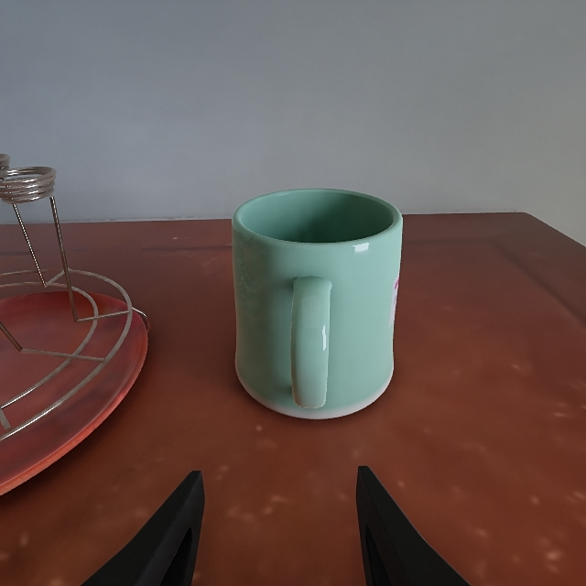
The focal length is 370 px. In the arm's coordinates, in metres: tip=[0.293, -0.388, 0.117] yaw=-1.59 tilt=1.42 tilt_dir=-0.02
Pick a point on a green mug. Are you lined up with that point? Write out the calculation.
Green mug: pixel (343, 276)
Spot straight below the gripper: (283, 556)
Gap right in the image ≈ 0.027 m
Gap up in the image ≈ 0.069 m
Image right, in the arm's axes = (cos(yaw), sin(yaw)) = (cos(-1.59), sin(-1.59)) = (-0.019, -1.000)
Image up, in the arm's axes = (-sin(yaw), cos(yaw)) = (1.000, -0.019)
Move = gap right × image right + gap up × image up = 0.027 × (-0.019, -1.000) + 0.069 × (1.000, -0.019) = (0.068, -0.028) m
Target = tip + move = (0.293, -0.388) + (0.068, -0.028) = (0.361, -0.416) m
Distance to move = √(0.068² + (-0.028)²) = 0.074 m
Lined up (within 0.02 m)? 0.074 ≥ 0.02, so no
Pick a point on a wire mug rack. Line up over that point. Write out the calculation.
Wire mug rack: pixel (62, 383)
Spot straight below the gripper: (283, 556)
Gap right in the image ≈ -0.133 m
Gap up in the image ≈ 0.090 m
Image right, in the arm's axes = (cos(yaw), sin(yaw)) = (cos(-1.59), sin(-1.59)) = (-0.019, -1.000)
Image up, in the arm's axes = (-sin(yaw), cos(yaw)) = (1.000, -0.019)
Move = gap right × image right + gap up × image up = -0.133 × (-0.019, -1.000) + 0.090 × (1.000, -0.019) = (0.093, 0.131) m
Target = tip + move = (0.293, -0.388) + (0.093, 0.131) = (0.386, -0.257) m
Distance to move = √(0.093² + 0.131²) = 0.161 m
Lined up before moving (within 0.02 m)? 0.161 ≥ 0.02, so no
